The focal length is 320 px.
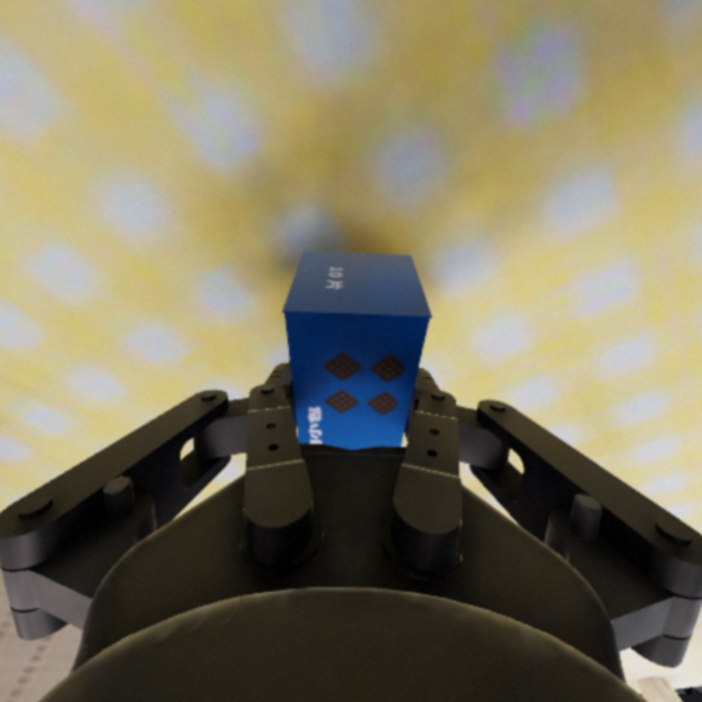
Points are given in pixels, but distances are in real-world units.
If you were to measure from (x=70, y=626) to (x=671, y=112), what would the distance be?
929 millimetres

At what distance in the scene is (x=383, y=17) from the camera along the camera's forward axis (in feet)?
0.32

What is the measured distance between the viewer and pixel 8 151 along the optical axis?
0.400ft

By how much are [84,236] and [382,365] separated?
15.5 cm

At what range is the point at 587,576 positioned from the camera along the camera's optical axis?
0.07 meters

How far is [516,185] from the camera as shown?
13.3 centimetres

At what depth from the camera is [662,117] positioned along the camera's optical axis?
0.12 metres

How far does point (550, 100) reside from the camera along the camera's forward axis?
0.11 metres

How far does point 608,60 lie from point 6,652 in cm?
91.0

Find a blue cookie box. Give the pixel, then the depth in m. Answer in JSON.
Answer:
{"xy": [330, 298], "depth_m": 0.103}

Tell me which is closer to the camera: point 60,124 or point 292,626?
point 292,626

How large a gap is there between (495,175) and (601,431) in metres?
0.21

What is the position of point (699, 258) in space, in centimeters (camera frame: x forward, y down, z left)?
(15.7, -5.0, -17.6)

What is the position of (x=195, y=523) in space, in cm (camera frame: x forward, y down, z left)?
(6.6, 3.1, 3.0)

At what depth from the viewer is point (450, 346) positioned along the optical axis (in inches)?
7.50

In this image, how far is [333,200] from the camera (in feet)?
0.45

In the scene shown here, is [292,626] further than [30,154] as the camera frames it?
No

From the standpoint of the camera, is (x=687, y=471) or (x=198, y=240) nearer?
(x=198, y=240)
